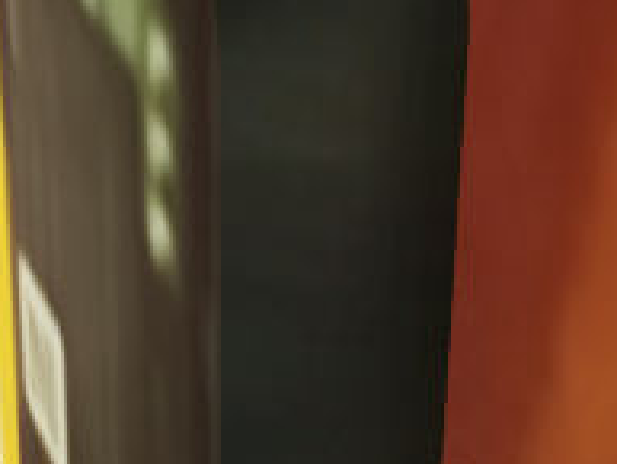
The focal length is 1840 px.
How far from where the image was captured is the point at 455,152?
0.214ft

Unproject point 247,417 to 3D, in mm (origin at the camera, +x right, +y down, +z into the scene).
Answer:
(-2, 7, 67)

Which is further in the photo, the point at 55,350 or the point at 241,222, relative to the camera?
the point at 55,350

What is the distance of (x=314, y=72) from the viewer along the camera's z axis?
62 millimetres

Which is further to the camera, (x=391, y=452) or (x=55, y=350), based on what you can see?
(x=55, y=350)

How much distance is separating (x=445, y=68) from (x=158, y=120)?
1.1cm

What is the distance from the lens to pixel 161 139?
2.69 inches

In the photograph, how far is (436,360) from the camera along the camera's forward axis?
0.226 feet

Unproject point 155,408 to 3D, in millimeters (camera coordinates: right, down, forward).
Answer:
(-6, 7, 76)

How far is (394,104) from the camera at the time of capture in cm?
6.3

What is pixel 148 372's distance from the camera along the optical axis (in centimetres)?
7.6

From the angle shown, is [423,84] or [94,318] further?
[94,318]

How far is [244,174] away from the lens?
62 millimetres

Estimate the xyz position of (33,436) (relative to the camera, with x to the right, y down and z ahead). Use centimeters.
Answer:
(-1.5, 1.2, 10.4)

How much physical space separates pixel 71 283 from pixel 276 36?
3.0 cm

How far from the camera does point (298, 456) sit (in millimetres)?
69

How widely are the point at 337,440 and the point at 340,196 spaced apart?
10mm

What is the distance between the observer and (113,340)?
3.19 inches
